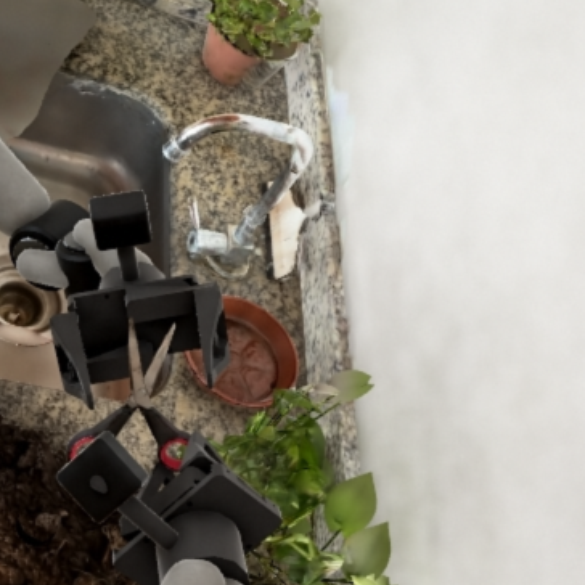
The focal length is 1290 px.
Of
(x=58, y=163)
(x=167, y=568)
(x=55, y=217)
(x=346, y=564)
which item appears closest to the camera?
(x=167, y=568)

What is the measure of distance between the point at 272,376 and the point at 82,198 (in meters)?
0.412

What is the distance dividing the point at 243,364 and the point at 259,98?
425mm

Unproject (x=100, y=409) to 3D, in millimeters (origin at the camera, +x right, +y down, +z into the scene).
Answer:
(-200, 121, 1330)

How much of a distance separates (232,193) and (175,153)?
246 millimetres

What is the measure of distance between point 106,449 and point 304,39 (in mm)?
926

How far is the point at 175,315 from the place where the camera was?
0.971 m

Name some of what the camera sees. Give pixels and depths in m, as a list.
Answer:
- potted plant (233, 47): 1.619 m
- chrome tap (216, 254): 1.477 m
- green uprooted plant (264, 457): 1.170 m

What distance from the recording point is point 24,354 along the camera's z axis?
1.524 m

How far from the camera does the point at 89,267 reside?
1.044m

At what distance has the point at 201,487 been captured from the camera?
82.8 cm

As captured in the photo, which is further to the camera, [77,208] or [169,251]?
[169,251]

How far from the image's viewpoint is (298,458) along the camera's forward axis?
1161 mm

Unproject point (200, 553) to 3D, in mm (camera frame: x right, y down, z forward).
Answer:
(-58, 164, 802)

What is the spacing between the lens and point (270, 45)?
1657mm

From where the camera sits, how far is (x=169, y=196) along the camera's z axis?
1537 millimetres

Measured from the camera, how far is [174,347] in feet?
3.313

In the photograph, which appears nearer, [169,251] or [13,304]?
[169,251]
